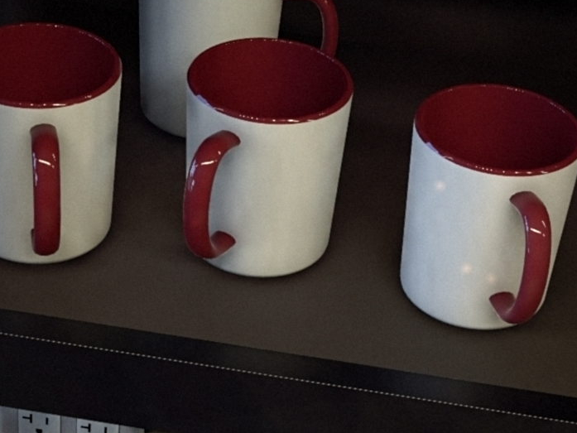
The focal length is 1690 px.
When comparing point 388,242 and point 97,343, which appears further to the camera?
point 388,242

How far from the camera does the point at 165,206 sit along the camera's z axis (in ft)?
2.955

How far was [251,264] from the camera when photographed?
0.846 meters

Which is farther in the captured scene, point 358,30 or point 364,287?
point 358,30

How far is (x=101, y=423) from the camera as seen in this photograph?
1283mm

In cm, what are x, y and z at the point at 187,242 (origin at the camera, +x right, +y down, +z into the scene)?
(-4.9, 1.3, 81.2)

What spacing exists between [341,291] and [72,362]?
0.141 meters

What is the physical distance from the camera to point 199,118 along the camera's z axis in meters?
0.814

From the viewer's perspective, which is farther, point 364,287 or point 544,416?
point 364,287

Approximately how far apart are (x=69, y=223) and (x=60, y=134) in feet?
0.181

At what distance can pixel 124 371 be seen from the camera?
80.5 centimetres

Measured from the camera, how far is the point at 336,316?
2.735ft

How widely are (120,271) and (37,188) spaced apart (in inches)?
3.44

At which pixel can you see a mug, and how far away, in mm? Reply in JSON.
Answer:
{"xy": [482, 228], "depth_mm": 793}

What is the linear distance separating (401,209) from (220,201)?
0.128 metres

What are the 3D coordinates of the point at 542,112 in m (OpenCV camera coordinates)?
(0.126, -0.052, 0.834)

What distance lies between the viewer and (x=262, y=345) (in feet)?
2.659

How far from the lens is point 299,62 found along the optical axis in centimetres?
86.2
